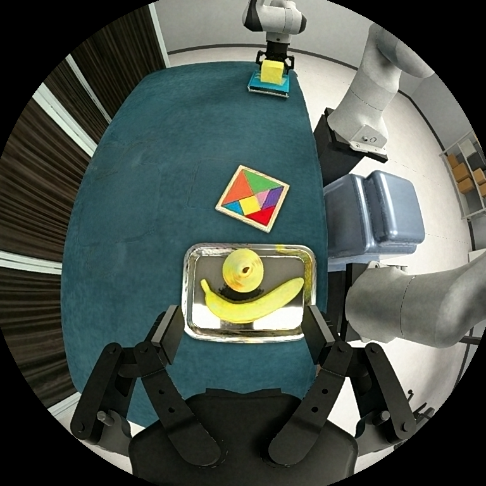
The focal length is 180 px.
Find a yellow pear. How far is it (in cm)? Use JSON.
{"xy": [240, 269], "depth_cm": 23.3}
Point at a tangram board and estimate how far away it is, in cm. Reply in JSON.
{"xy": [245, 219], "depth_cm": 34.8}
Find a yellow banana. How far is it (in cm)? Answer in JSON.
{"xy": [237, 315], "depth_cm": 28.6}
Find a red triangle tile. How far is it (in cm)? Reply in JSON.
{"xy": [262, 216], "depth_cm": 35.0}
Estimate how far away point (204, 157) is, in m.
0.387
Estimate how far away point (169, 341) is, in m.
0.085
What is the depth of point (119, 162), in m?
0.389
